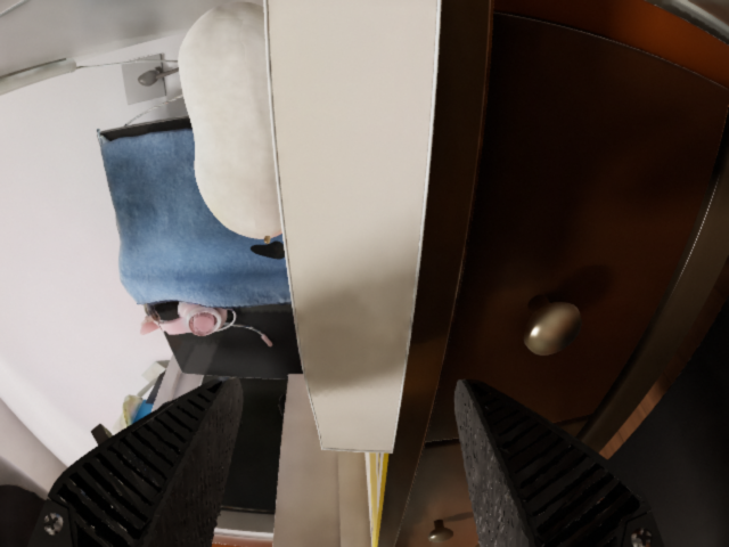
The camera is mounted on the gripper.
- the white yellow shopping bag at (x=381, y=489) distance from the pink headset at (x=197, y=316): 543 mm
- distance from camera to the pink headset at (x=197, y=316): 624 mm
- straight-line distance the thick white book at (x=353, y=207) to point (x=452, y=499): 334 mm
- the thick white book at (x=353, y=207) depth from viewpoint: 63 mm
- nearer to lens (point (x=343, y=501) / the white yellow shopping bag at (x=381, y=489)): the white yellow shopping bag at (x=381, y=489)
- point (x=341, y=209) distance from lens: 63 mm
- farthest of point (x=591, y=227) and point (x=142, y=186): point (x=142, y=186)
- depth reading for point (x=452, y=499): 297 mm
